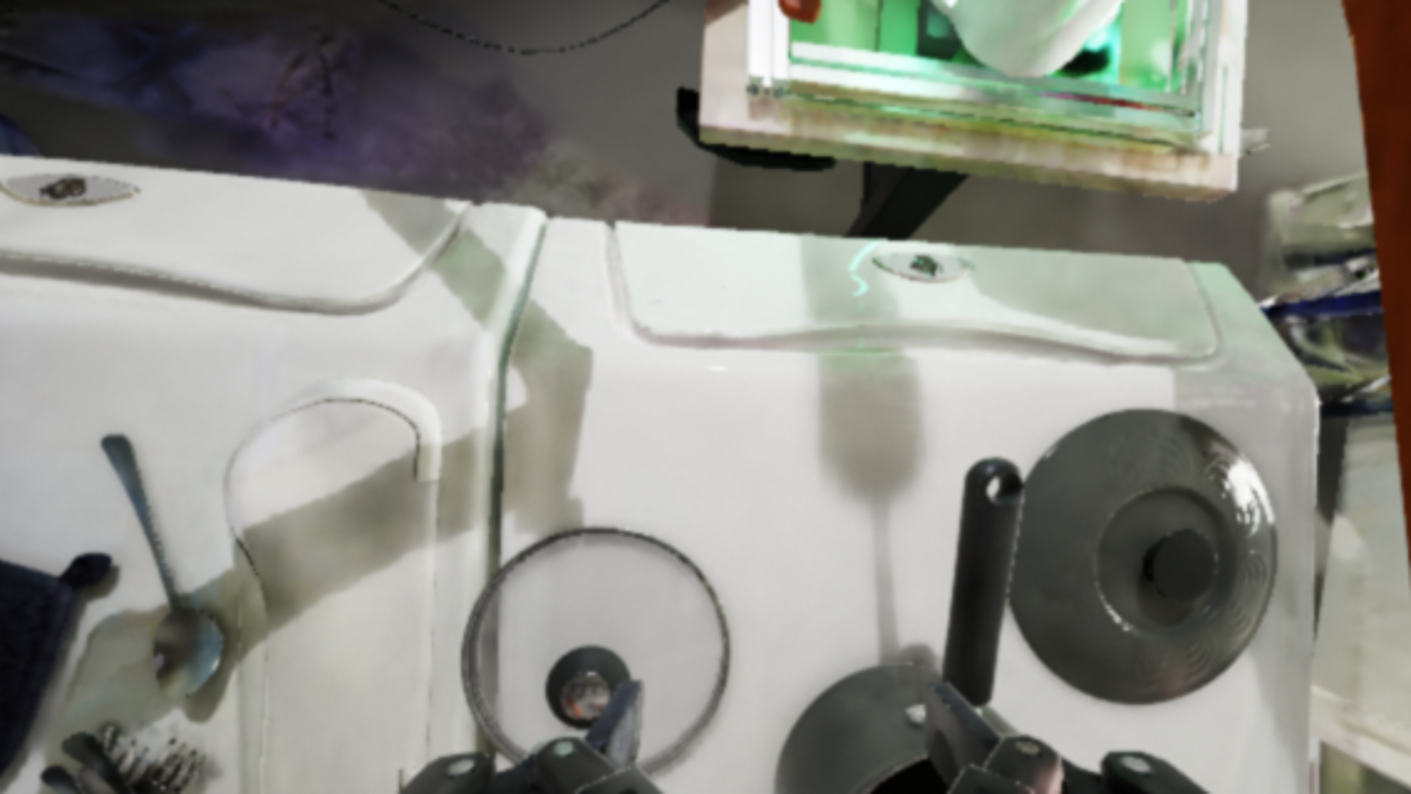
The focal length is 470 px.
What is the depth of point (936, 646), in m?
0.380
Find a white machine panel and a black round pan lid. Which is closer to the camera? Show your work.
White machine panel: at (710, 269), depth ≈ 40.8 cm
Black round pan lid: at (1179, 591), depth ≈ 35.8 cm
Depths: 35.8 < 40.8
Closer to the camera: black round pan lid
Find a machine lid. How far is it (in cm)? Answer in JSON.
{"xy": [350, 527], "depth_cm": 32.4}
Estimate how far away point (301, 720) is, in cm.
32.6
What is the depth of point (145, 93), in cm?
111.8
